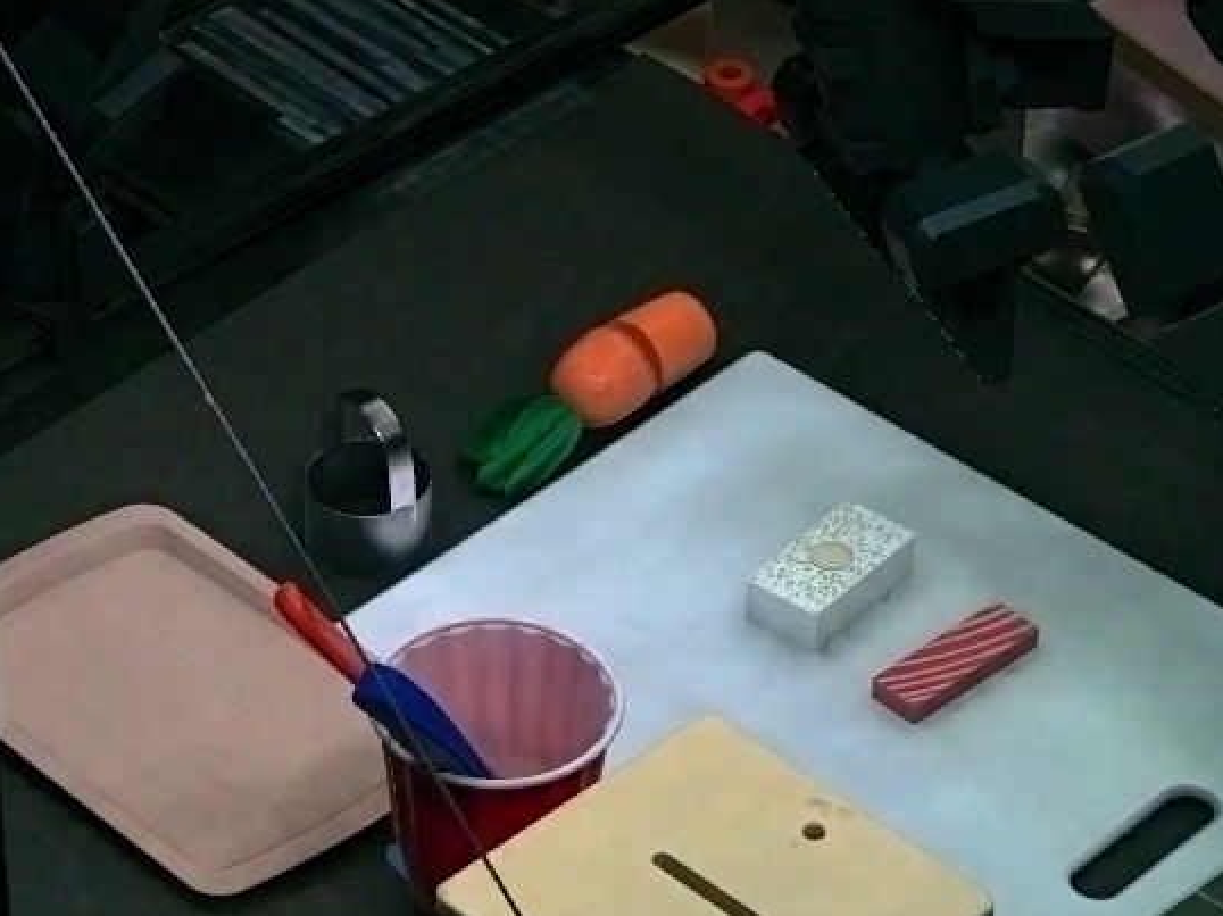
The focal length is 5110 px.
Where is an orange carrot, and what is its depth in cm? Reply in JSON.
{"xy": [614, 376], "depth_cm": 224.4}
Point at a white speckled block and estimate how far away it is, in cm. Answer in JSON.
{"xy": [860, 564], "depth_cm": 214.3}
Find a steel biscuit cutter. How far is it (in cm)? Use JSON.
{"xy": [389, 537], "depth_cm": 218.0}
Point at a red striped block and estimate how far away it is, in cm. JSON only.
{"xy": [926, 694], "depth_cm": 209.7}
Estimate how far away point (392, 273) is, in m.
2.363
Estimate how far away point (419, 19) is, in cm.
253.0
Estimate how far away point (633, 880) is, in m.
1.881
